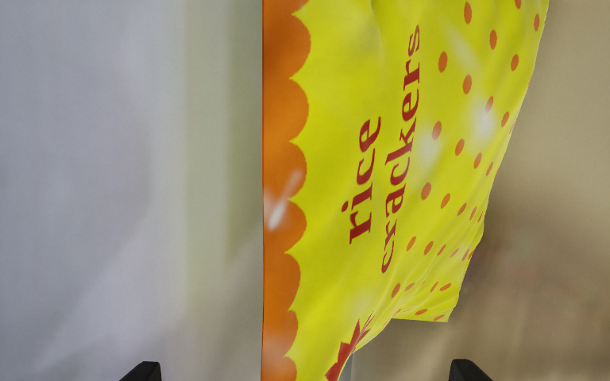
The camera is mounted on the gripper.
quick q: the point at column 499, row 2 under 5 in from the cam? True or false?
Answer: False.
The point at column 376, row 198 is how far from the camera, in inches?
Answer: Maybe 5.5 in.
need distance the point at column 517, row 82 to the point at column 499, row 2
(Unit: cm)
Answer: Around 2.3 cm.
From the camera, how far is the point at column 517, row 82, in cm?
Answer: That's 18.3 cm.
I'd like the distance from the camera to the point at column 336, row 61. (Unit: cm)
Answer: It's about 11.9 cm away.
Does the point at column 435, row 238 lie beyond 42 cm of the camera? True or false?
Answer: False.
